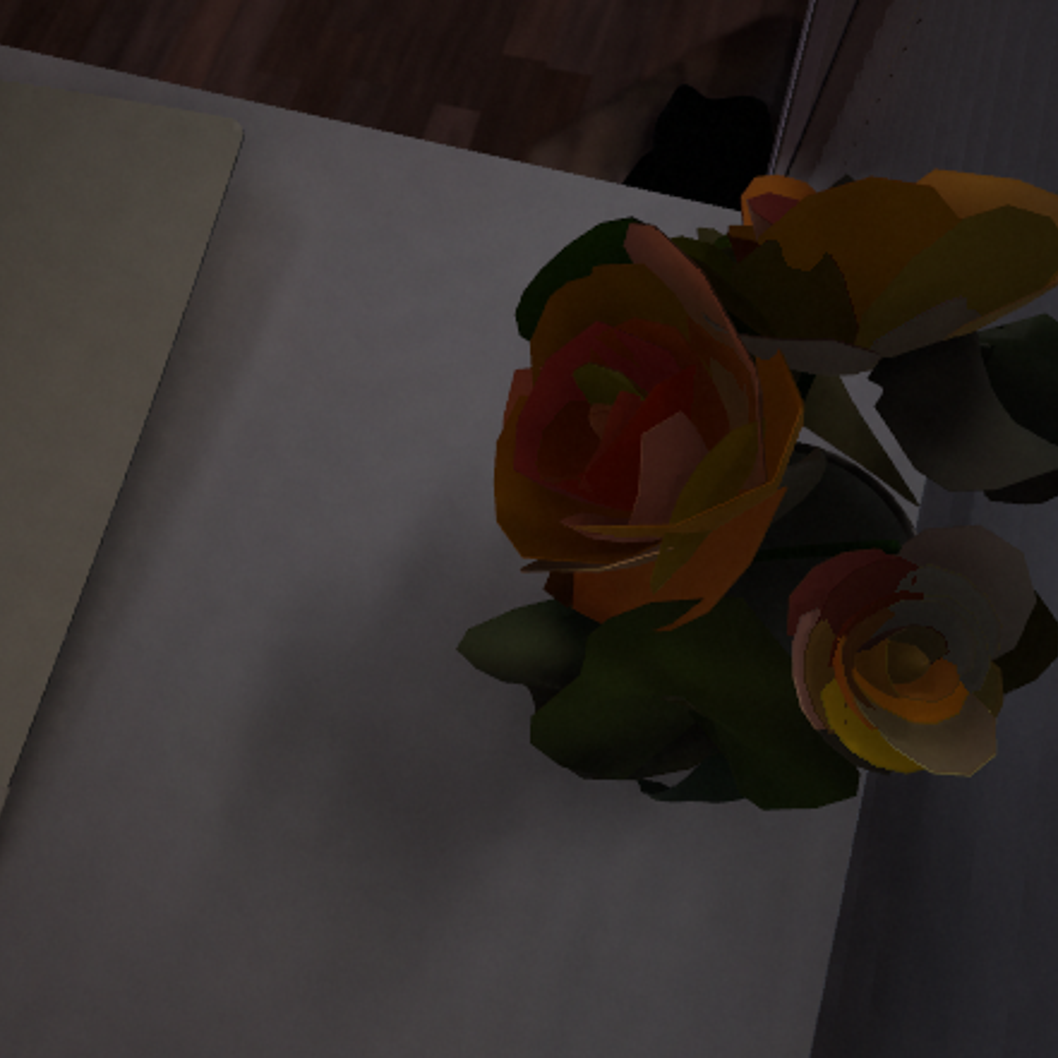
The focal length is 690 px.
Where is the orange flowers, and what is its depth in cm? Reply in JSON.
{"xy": [725, 555], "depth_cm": 11.4}
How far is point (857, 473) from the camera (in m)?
0.165
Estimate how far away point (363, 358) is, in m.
0.253
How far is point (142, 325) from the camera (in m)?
0.239
